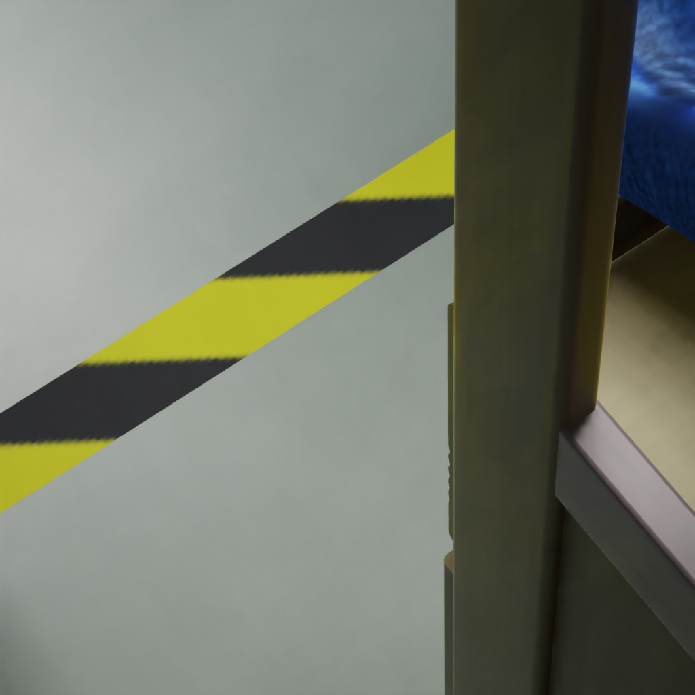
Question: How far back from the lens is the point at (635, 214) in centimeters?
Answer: 68.5 centimetres

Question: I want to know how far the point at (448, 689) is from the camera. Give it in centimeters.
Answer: 89.0 centimetres

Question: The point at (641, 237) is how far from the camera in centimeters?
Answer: 68.2 centimetres

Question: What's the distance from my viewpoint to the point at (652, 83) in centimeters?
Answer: 62.1 centimetres

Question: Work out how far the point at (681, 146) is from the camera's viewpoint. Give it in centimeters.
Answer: 61.9 centimetres

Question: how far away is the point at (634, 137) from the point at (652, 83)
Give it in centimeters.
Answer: 1.4 centimetres

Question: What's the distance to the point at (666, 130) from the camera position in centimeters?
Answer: 62.0 centimetres

